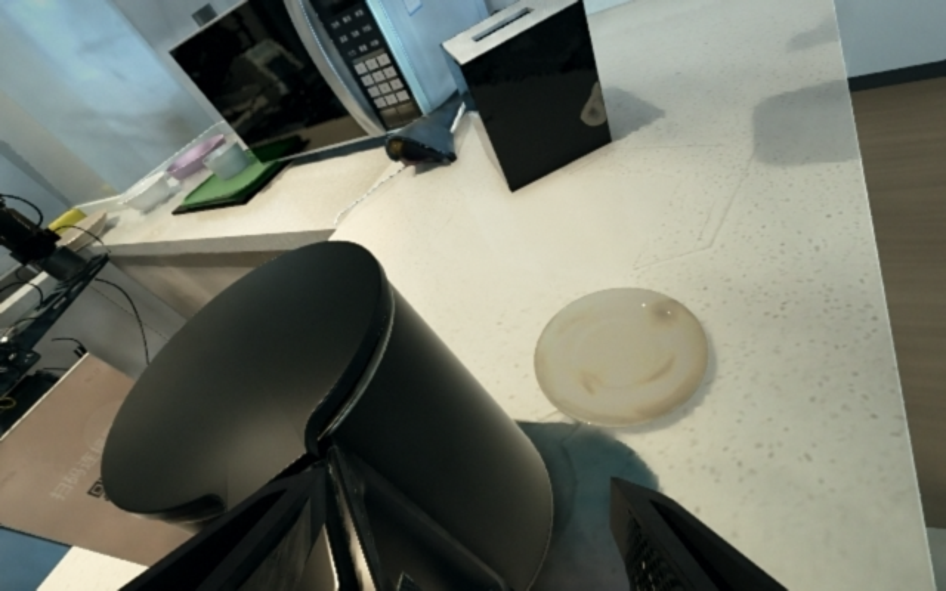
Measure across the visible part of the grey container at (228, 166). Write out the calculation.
True size ≈ 8.8 cm
Edge pixels: (212, 172), (243, 149)
Size in pixels = √((243 - 212)² + (172 - 149)²) = 39 px
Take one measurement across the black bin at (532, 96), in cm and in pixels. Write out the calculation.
True size ≈ 14.8 cm
Edge pixels: (515, 35), (556, 169)
Size in pixels = √((556 - 515)² + (169 - 35)²) = 140 px
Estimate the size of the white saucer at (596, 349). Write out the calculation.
True size ≈ 11.5 cm
Edge pixels: (533, 358), (709, 358)
Size in pixels = 709 - 533 = 176 px
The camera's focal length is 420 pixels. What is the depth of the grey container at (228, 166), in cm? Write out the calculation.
Depth = focal length · true size / size in pixels = 420 · 8.8 / 39 = 94.8 cm
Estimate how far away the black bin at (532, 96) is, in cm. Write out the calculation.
Depth = focal length · true size / size in pixels = 420 · 14.8 / 140 = 44.4 cm
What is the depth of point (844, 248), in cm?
28.9
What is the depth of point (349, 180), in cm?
75.6
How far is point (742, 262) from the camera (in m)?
0.314
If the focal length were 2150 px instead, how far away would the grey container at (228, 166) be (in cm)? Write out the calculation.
Depth = focal length · true size / size in pixels = 2150 · 8.8 / 39 = 485.1 cm
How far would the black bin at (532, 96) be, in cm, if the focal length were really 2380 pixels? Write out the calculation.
Depth = focal length · true size / size in pixels = 2380 · 14.8 / 140 = 251.6 cm
